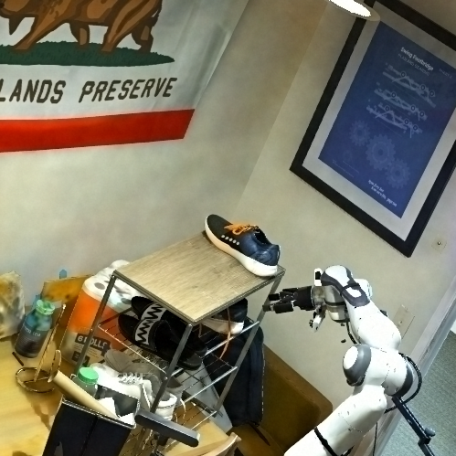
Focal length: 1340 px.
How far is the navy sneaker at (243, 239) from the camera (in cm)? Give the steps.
Physical size ≈ 12.6 cm
Opposite edges: (232, 256), (255, 225)
Size in pixels = √((255 - 232)² + (256 - 225)²) = 39 px
Distance = focal length × physical size / size in pixels = 1340 × 12.6 / 39 = 432.9 cm
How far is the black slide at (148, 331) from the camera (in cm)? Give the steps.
Physical size ≈ 9.9 cm
Opposite edges: (140, 348), (154, 319)
Size in pixels = √((154 - 140)² + (348 - 319)²) = 32 px
Distance = focal length × physical size / size in pixels = 1340 × 9.9 / 32 = 414.6 cm
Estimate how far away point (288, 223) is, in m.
5.302
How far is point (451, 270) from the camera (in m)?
4.872
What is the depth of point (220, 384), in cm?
522.1
